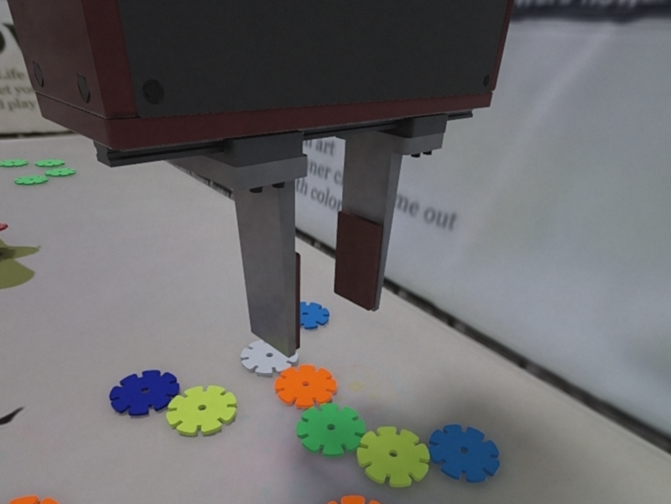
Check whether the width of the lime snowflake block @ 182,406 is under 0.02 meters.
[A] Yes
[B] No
B
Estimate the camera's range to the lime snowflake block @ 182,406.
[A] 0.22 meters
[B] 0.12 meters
A
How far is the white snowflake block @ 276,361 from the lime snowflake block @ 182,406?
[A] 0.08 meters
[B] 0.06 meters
B
